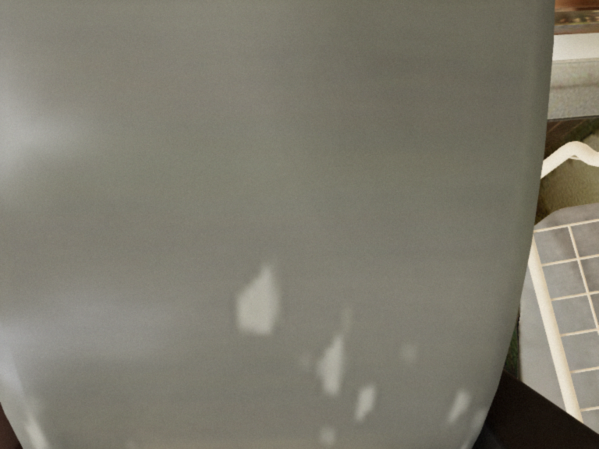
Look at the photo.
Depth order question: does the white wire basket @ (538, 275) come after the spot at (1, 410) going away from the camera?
Yes.
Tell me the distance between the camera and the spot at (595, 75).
It's 126.8cm away.
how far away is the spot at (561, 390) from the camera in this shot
58.0cm or so.
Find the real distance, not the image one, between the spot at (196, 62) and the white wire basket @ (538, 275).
61.7cm
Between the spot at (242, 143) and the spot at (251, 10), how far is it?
Roughly 1.0cm.
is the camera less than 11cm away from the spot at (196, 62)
Yes.
